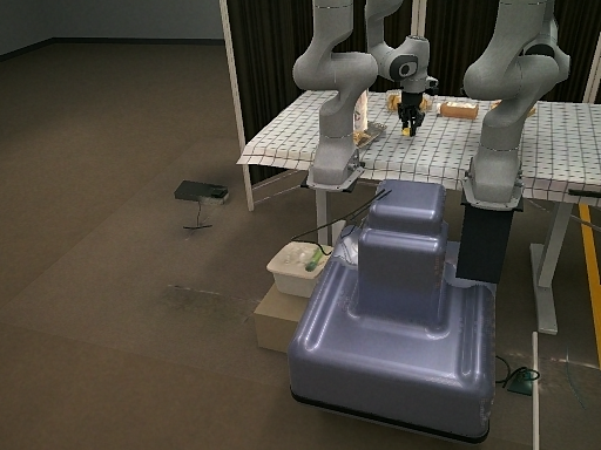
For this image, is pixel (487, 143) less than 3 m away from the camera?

yes

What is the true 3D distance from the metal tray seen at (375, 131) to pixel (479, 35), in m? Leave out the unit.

1.06

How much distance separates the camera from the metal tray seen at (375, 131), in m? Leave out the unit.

1.92

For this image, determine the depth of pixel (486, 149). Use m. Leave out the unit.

1.43

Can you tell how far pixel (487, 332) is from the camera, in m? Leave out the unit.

1.48

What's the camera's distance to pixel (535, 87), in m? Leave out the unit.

1.32

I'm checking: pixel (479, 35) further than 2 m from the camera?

yes

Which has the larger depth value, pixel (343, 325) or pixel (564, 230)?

pixel (564, 230)

